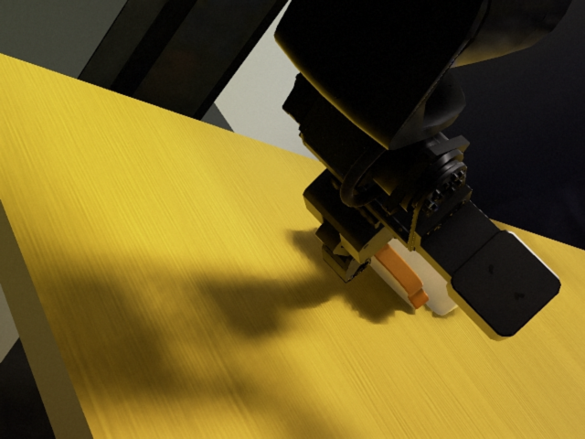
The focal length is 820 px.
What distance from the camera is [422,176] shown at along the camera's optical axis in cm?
39.9

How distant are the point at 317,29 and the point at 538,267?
0.19 m

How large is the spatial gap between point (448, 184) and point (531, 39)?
7.9cm

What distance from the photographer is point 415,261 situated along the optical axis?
767mm

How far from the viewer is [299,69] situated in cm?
36.5

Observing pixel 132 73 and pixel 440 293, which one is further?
pixel 132 73

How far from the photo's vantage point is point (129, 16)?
1035 mm

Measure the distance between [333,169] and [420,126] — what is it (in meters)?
0.14

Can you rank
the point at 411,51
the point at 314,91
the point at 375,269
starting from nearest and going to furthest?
the point at 411,51
the point at 314,91
the point at 375,269

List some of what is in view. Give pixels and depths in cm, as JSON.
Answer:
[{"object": "bread slice", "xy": [389, 263], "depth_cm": 64.8}]

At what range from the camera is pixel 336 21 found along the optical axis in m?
0.34

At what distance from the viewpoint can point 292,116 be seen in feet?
1.43

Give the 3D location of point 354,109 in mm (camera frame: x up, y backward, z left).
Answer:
(47, -350, -26)

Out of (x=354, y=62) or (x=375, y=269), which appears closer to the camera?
(x=354, y=62)

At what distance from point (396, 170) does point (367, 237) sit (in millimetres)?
109

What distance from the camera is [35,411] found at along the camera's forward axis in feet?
3.24

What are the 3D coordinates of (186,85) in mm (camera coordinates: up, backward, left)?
(176, -1073, 140)

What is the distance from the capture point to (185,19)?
1.00 meters
